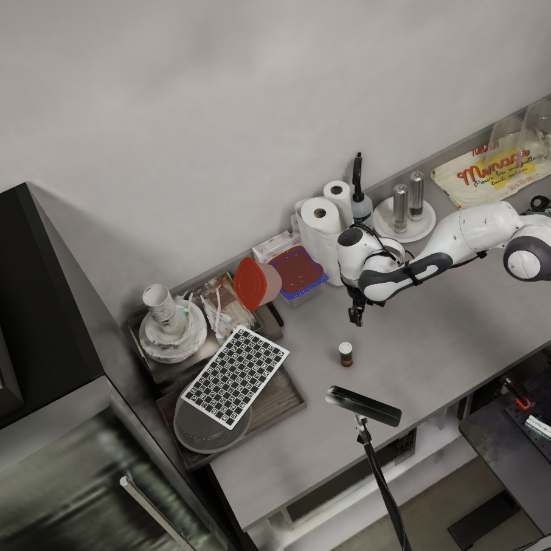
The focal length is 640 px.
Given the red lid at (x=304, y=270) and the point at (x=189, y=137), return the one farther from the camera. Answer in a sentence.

I'd go with the red lid at (x=304, y=270).

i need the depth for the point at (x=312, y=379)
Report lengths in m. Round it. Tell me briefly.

Close to 2.0 meters.

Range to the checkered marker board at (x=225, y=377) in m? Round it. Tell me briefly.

Close to 2.0 meters.

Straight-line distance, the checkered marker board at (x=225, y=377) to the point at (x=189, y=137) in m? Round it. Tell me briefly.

Roughly 0.7 meters in a straight line.

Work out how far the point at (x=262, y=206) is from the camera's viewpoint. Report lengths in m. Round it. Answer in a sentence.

It's about 2.1 meters away.

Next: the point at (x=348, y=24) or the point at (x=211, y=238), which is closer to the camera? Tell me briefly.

The point at (x=348, y=24), I think.

